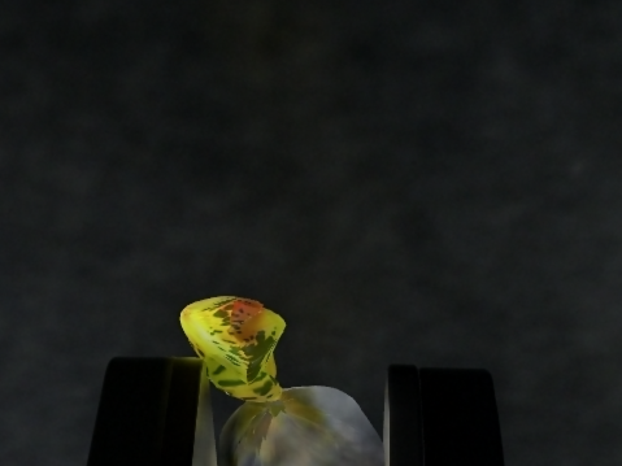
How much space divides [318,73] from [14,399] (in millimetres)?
47

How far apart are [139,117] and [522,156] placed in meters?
0.033

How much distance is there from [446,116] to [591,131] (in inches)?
0.50

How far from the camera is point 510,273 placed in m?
0.110

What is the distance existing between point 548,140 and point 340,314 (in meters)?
0.026

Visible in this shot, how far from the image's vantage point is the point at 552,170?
0.341 feet

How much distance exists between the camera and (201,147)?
10.3cm

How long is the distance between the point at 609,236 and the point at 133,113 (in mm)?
44

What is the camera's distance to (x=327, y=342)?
0.377 ft

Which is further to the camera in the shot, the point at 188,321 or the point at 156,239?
the point at 156,239

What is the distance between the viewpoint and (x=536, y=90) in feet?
0.327

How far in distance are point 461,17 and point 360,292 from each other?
0.029 metres

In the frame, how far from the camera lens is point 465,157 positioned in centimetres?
10.3

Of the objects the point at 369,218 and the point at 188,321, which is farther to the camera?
the point at 369,218

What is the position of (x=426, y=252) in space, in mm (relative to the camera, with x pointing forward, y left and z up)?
(109, -11, -2)

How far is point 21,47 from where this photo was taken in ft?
0.320

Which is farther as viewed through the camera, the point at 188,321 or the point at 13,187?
the point at 13,187

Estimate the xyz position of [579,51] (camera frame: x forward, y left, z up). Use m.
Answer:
(0.098, -0.022, 0.015)

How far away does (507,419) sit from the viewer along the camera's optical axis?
121 mm

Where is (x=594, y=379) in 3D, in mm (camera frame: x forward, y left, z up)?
(118, -28, -14)

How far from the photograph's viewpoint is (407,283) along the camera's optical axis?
111 millimetres
